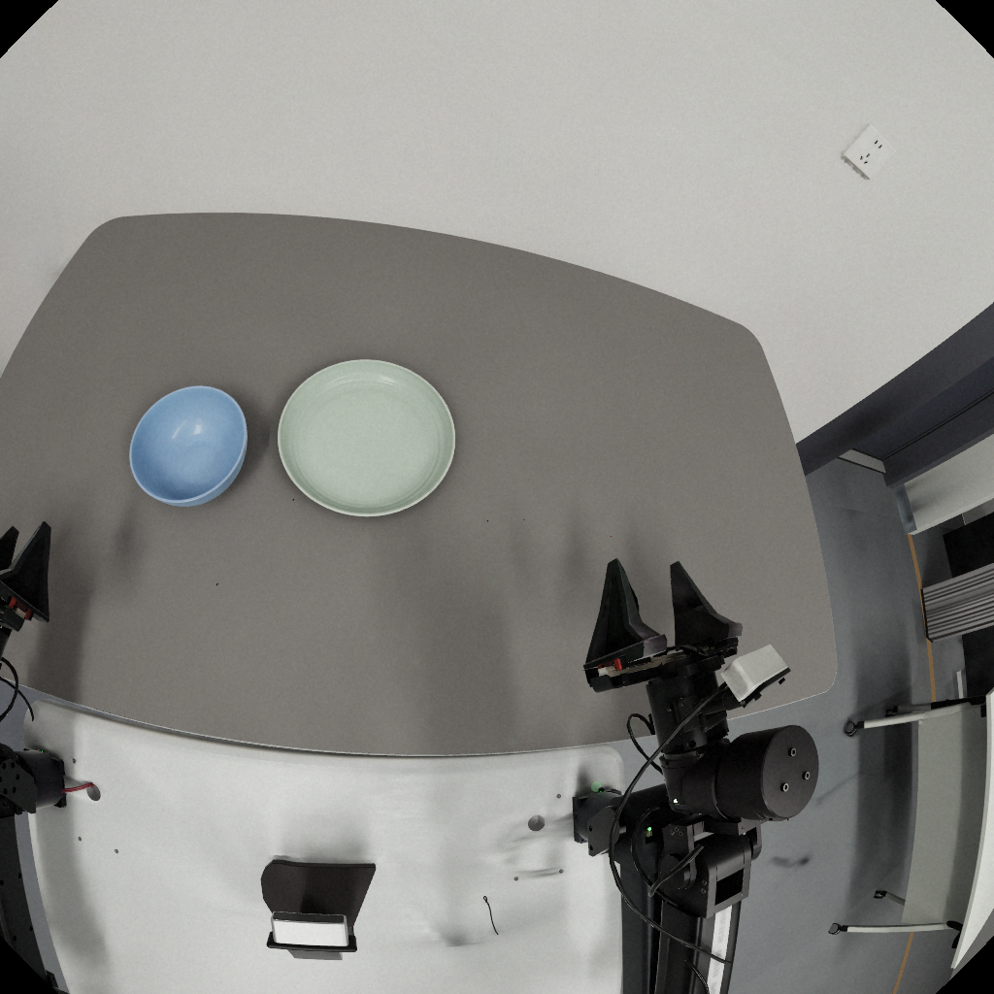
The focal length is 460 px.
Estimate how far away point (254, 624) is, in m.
0.396
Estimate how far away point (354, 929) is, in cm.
29.2
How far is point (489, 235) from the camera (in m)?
0.700
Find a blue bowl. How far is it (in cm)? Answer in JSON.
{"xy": [178, 457], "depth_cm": 42.3}
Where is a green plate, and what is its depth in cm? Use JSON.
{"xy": [372, 413], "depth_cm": 51.6}
